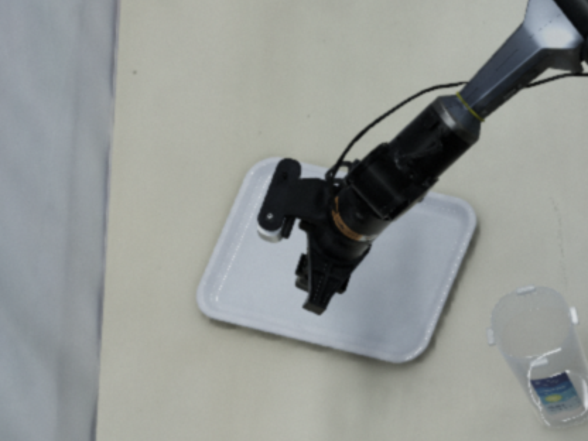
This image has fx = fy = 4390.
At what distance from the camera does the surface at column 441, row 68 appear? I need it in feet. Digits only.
15.1
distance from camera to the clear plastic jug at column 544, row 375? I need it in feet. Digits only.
13.9
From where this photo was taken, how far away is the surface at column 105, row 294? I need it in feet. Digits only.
15.0
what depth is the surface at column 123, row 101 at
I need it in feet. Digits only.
15.4
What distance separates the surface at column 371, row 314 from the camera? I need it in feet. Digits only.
14.7
